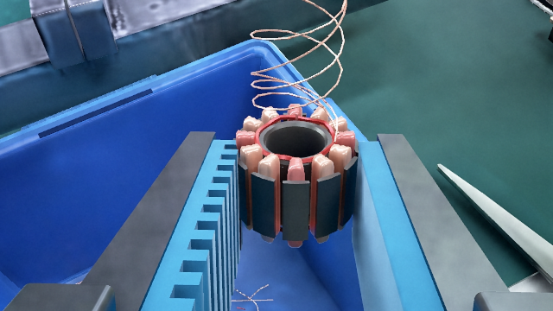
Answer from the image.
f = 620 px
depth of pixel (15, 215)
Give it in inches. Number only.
7.5

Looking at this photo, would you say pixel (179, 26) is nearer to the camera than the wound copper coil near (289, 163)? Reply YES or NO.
NO

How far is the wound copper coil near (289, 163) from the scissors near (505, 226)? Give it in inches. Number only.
6.4

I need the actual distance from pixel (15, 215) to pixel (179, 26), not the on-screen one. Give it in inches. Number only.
3.6

